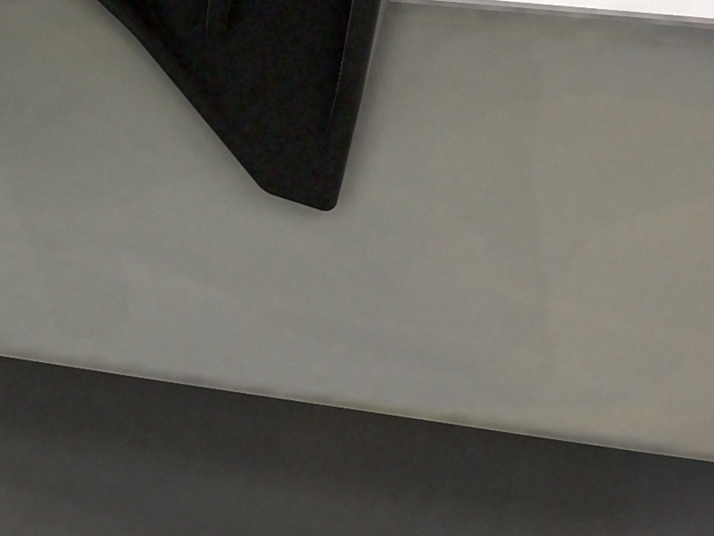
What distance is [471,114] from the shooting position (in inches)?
13.63

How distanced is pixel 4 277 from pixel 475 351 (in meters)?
0.084

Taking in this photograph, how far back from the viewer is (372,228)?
0.367 m

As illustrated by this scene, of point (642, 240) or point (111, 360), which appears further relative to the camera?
point (111, 360)

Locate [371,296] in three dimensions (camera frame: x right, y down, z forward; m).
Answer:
(0.002, 0.005, 0.377)

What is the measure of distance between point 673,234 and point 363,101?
5.3 cm

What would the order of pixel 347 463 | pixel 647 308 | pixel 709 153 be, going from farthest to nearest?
pixel 347 463 > pixel 647 308 > pixel 709 153

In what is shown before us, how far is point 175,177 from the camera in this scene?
0.370 metres

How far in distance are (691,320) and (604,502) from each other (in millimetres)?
82

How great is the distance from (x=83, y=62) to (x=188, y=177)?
2.7cm

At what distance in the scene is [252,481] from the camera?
0.438 metres

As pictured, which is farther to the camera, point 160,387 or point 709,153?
point 160,387

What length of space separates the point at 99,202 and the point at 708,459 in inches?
4.38

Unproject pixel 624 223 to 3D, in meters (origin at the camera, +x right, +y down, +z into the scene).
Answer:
(0.042, -0.007, 0.354)

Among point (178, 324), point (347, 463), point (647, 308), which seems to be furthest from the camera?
point (347, 463)

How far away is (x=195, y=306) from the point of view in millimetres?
388

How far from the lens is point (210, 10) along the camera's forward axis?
1.098ft

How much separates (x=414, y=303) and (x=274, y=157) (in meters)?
0.037

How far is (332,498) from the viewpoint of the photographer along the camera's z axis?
1.427ft

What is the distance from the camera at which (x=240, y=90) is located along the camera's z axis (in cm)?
34.9

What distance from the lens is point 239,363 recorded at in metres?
0.394

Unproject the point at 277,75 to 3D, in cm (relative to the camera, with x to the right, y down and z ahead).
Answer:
(-1.2, -2.9, 34.5)

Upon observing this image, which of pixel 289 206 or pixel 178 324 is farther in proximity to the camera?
pixel 178 324
